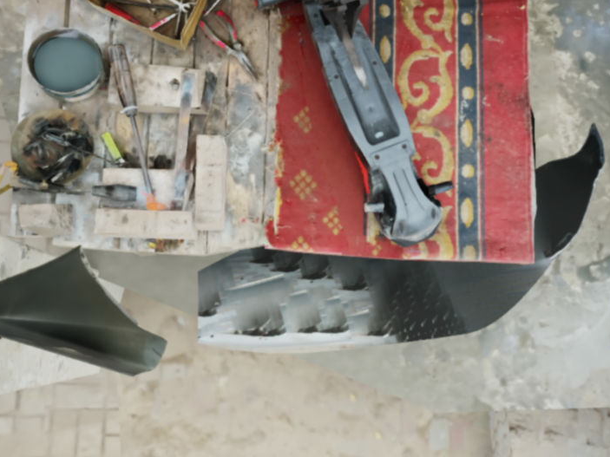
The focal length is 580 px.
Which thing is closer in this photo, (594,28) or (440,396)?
(440,396)

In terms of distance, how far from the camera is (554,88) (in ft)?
7.54

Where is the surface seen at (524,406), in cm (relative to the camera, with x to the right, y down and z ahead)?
(79.3, 64.3, 210.2)

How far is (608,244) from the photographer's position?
2224 mm

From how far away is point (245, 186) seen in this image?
4.411ft

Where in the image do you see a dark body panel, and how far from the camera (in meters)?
(67, 295), 1.157 meters

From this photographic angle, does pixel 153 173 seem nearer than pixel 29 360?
Yes

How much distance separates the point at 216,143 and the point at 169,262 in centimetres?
90.3

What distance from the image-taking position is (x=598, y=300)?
86.12 inches

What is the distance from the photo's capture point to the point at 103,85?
134.1 cm

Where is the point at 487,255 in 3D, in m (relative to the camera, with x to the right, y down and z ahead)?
(0.432, 0.064, 1.372)

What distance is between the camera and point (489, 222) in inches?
54.66

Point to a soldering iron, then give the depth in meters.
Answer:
(121,85), 1.242 meters

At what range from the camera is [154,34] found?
1.31 metres

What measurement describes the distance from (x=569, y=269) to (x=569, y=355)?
1.044 ft

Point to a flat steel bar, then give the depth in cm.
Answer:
[186,95], 129.2 cm

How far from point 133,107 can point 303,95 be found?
1.315 ft

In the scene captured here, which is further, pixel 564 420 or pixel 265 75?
pixel 564 420

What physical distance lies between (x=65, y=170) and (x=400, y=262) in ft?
3.07

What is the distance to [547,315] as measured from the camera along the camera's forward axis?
216.0 centimetres

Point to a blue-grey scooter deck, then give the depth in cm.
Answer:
(379,146), 129.4 cm
